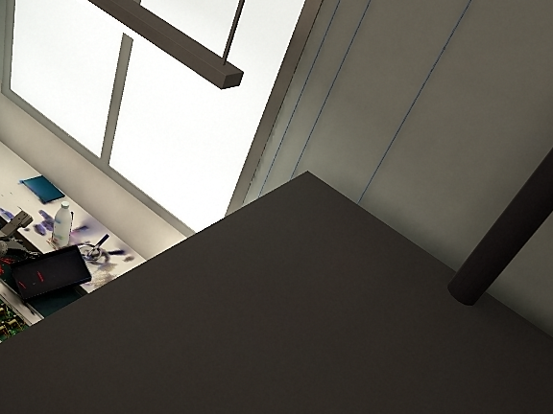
point (125, 391) range from camera: 758 mm
depth at the bottle at (60, 231): 2104 mm
real distance the teal box at (44, 191) to the bottle at (60, 231): 371 mm
the teal box at (44, 191) rearward offset from the black tray at (59, 263): 431 mm
point (487, 331) depth (from camera): 1166 mm
distance from camera to point (407, 343): 1040 mm
camera distance point (282, 370) minus point (92, 386): 133 mm
farther object (point (226, 280) | point (305, 206)): Point (305, 206)
